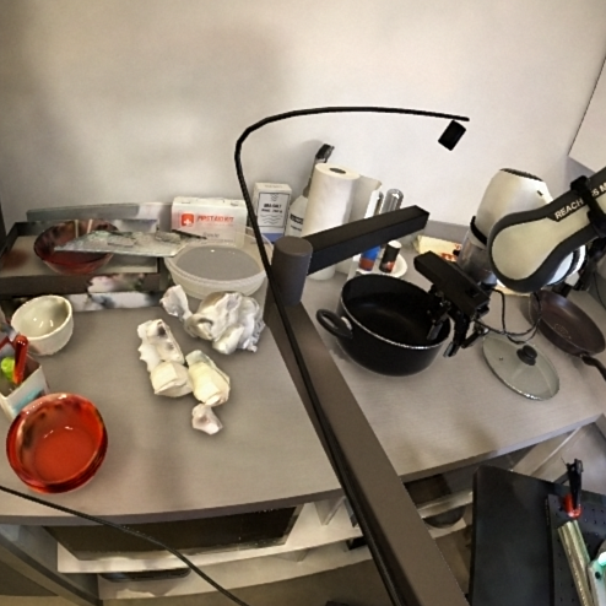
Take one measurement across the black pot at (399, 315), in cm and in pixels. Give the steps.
Real size ≈ 25.5 cm
Edges: (347, 280), (430, 364)
Size in pixels = √((430 - 347)² + (364 - 280)²) = 118 px
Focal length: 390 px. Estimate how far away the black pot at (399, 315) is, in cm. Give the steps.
Distance = focal length · real size / size in pixels = 390 · 25.5 / 118 = 84.3 cm
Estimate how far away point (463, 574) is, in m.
1.35
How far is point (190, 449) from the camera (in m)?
0.57
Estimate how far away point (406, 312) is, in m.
0.92
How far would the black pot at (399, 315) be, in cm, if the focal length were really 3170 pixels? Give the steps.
Distance = focal length · real size / size in pixels = 3170 · 25.5 / 118 = 685.0 cm
